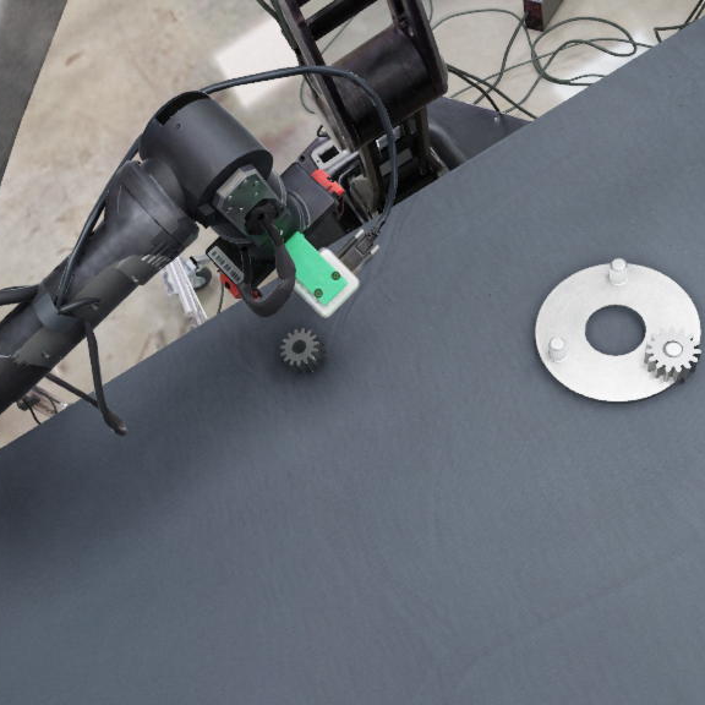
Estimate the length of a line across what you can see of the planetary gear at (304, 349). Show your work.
True size ≈ 4.2 cm
Edge pixels: (286, 364), (318, 338)
Size in the image = √((318 - 286)² + (364 - 338)²) = 41 px
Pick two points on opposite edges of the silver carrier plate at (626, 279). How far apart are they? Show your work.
True size ≈ 13.9 cm
Edge pixels: (578, 396), (651, 269)
Size in the image = √((651 - 578)² + (396 - 269)²) = 146 px
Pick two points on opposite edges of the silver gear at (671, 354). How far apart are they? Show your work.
True size ≈ 4.4 cm
Edge pixels: (645, 352), (699, 358)
Size in the image = √((699 - 645)² + (358 - 352)²) = 54 px
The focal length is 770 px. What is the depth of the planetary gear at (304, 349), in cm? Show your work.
Distance = focal length · true size / size in the image = 770 · 4.2 / 41 = 78.9 cm
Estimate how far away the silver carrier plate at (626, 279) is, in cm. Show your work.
Distance = focal length · true size / size in the image = 770 · 13.9 / 146 = 73.3 cm
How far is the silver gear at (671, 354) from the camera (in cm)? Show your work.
Distance = focal length · true size / size in the image = 770 · 4.4 / 54 = 62.7 cm
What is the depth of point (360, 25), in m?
2.202
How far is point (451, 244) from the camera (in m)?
0.807
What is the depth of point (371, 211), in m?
1.472
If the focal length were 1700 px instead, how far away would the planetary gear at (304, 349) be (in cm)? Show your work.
Distance = focal length · true size / size in the image = 1700 · 4.2 / 41 = 174.1 cm
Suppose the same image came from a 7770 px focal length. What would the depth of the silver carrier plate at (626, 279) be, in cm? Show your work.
Distance = focal length · true size / size in the image = 7770 · 13.9 / 146 = 739.7 cm
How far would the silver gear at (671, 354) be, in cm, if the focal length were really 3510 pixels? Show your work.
Distance = focal length · true size / size in the image = 3510 · 4.4 / 54 = 286.0 cm
